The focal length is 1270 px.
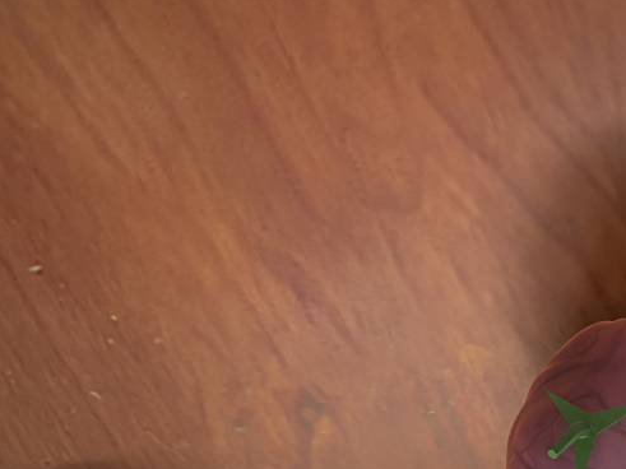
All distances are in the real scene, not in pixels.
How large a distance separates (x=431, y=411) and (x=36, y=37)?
0.108 m

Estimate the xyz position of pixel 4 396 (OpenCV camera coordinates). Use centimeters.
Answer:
(-7.1, 3.8, 29.7)

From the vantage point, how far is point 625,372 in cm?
19.5

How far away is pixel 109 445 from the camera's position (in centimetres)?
29.4

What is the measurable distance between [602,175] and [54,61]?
0.107 m

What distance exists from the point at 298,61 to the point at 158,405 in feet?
0.301

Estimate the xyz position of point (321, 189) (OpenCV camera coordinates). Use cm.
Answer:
(0.2, -0.9, 24.5)

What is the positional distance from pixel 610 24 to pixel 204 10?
7.4 centimetres

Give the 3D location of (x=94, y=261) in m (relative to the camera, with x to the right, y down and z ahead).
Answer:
(-0.046, 0.006, 0.270)

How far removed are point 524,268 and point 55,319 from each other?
10.6 centimetres

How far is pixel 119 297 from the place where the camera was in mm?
273

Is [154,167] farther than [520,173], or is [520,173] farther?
[154,167]

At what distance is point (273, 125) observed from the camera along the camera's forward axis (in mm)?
241

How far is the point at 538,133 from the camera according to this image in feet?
0.739

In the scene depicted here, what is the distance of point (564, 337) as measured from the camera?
243 millimetres

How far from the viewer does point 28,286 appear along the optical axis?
27.9 centimetres

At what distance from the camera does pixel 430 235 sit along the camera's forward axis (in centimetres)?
24.2

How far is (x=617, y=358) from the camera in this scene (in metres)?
0.199
